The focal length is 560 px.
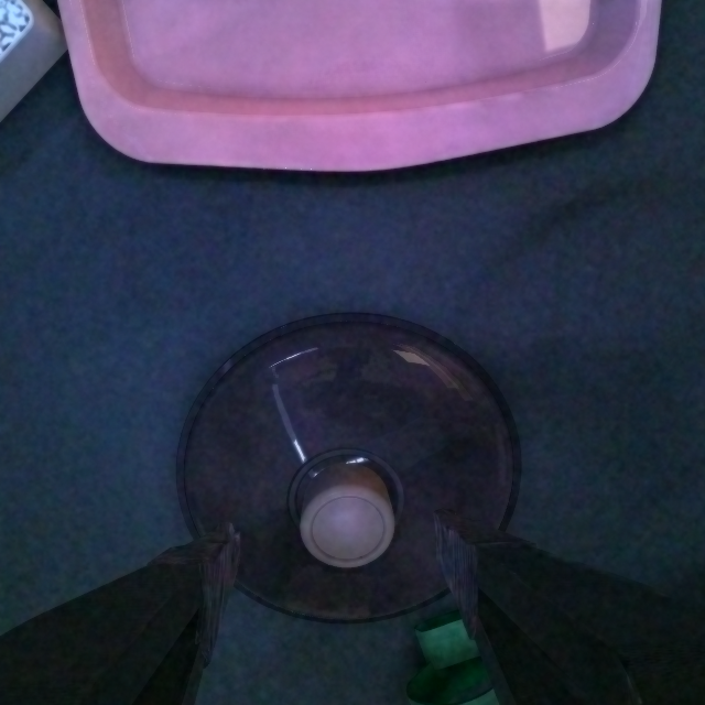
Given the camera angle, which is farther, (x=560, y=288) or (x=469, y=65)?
(x=560, y=288)

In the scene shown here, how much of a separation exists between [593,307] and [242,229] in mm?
111

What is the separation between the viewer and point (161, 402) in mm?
177

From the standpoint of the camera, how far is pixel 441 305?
172 millimetres

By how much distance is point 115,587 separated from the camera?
0.337ft

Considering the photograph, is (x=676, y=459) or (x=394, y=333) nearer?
(x=394, y=333)

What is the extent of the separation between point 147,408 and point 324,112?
0.343ft

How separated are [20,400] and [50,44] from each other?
4.06 inches

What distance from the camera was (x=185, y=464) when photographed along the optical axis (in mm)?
179

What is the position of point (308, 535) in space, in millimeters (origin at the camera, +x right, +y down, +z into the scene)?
(-13, 53, 160)

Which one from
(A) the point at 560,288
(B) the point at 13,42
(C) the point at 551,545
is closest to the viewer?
(B) the point at 13,42

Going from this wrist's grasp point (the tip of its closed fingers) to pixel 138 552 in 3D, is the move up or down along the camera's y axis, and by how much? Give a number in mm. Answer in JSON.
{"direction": "down", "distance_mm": 22}

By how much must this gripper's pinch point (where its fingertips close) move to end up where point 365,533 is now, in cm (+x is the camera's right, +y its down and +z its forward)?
(0.8, 0.5, 1.3)

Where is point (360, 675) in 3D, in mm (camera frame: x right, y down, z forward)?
(3, 124, 212)

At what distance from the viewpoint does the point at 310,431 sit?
0.553ft

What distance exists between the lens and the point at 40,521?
0.616 ft

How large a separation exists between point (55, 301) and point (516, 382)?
0.145m

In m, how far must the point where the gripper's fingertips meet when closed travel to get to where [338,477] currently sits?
0.018

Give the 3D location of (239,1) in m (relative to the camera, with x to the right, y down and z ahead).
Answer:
(-0.029, -0.091, 0.145)

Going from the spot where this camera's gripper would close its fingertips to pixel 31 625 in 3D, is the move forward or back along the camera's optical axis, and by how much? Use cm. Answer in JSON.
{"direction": "back", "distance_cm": 6.1}

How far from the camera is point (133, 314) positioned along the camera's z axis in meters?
0.169

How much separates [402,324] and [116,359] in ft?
0.294

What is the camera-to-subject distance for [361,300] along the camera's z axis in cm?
17.1

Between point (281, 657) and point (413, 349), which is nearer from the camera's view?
point (413, 349)

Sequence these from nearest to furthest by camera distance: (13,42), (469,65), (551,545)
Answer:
(13,42)
(469,65)
(551,545)

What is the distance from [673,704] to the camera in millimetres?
69

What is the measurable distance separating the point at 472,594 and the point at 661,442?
0.105 metres
